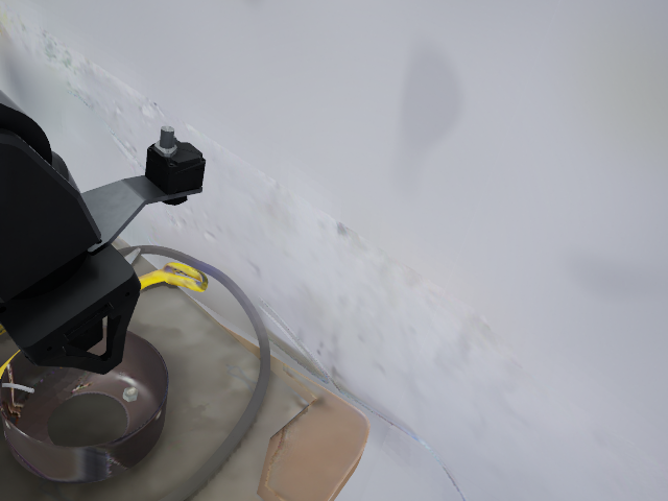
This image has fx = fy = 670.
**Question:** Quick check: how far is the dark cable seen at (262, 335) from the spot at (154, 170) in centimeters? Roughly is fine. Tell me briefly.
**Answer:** They're about 21 cm apart.

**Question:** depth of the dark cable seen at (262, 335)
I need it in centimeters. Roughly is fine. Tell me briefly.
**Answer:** Maybe 55 cm.

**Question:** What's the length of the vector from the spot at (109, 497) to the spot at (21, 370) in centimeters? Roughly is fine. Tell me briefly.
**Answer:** Looks like 11 cm.

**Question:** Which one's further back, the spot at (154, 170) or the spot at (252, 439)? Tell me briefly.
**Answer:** The spot at (252, 439) is deeper.

